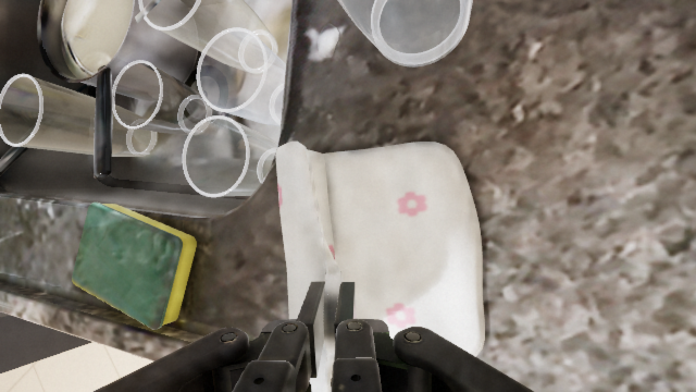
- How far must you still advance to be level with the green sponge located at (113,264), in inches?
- 5.0 in
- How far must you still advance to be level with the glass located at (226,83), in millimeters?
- 247 mm
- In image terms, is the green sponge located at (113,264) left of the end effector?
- yes
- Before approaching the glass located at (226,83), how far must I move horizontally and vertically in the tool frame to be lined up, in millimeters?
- 139 mm to the left, 132 mm up
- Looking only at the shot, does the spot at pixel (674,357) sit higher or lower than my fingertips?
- lower
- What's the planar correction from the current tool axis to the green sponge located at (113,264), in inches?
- 7.9 in to the left, 1.3 in down
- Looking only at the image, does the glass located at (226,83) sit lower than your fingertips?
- no
